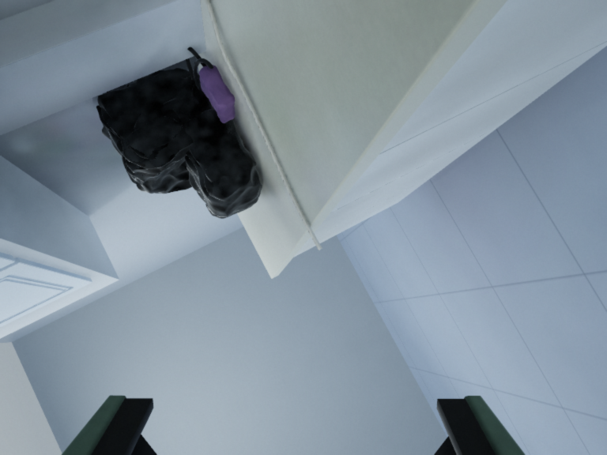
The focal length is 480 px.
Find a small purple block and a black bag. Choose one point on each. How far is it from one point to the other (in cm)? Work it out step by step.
Small purple block: pixel (209, 87), depth: about 112.2 cm
Black bag: pixel (224, 187), depth: about 120.4 cm
Gap across the image: about 22.7 cm
Depth gap = 120.4 - 112.2 = 8.2 cm
Distance = sqrt(gap across the image^2 + depth gap^2) = sqrt(22.7^2 + 8.2^2) = 24.1 cm
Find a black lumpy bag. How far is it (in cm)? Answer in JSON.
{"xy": [151, 155], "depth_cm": 117.8}
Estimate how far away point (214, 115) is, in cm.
120.1
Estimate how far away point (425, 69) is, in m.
0.39
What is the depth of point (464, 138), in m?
1.34
